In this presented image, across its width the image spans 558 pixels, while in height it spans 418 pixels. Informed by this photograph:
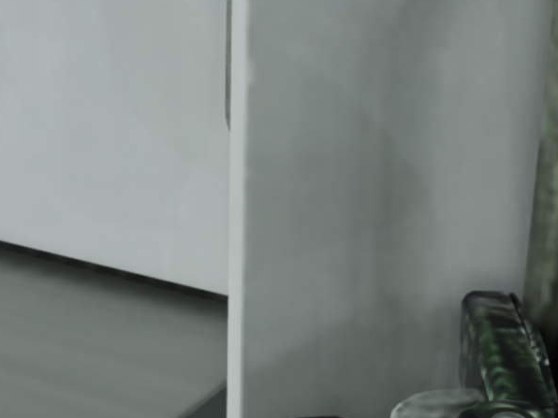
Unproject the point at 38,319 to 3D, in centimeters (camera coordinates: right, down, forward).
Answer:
(-9.3, 4.3, 46.8)

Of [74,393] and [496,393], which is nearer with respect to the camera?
[496,393]

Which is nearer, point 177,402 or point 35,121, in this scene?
point 177,402

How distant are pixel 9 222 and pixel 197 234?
0.318 feet

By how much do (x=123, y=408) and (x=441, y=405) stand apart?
278mm

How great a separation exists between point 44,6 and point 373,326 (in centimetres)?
33.0

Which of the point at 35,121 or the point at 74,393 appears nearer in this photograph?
the point at 74,393

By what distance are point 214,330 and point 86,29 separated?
0.13m

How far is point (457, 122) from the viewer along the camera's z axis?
17.4 cm

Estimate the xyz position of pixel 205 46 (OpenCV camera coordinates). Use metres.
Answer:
(-0.028, -0.061, 0.447)

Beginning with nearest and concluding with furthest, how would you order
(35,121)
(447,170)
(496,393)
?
(496,393), (447,170), (35,121)

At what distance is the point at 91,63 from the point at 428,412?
1.181ft

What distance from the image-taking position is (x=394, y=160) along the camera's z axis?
175mm

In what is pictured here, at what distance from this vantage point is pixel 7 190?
1.697ft

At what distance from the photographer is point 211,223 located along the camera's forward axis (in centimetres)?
46.9

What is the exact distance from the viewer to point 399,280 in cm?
18.2

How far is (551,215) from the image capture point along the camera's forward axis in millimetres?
149

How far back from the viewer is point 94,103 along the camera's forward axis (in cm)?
48.1

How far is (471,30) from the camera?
0.17 meters

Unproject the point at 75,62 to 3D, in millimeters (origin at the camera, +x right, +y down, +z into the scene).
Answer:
(-81, -59, 479)

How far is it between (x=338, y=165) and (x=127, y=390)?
25.8 cm

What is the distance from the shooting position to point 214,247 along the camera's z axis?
47.2cm

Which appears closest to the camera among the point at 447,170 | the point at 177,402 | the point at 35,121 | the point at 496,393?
the point at 496,393
